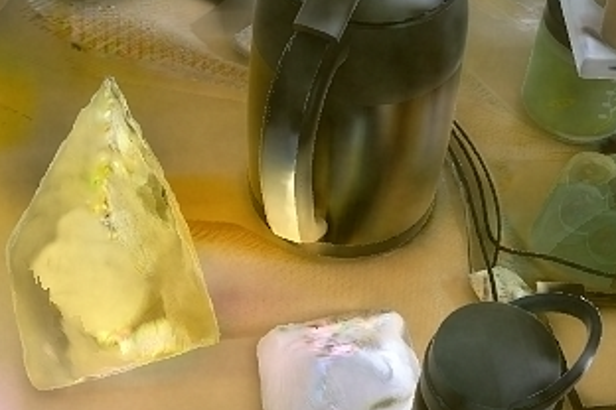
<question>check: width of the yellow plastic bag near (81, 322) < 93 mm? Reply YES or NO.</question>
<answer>NO</answer>
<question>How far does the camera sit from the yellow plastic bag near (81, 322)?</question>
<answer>about 723 mm</answer>
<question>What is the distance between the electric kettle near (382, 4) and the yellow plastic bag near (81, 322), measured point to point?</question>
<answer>about 274 mm</answer>
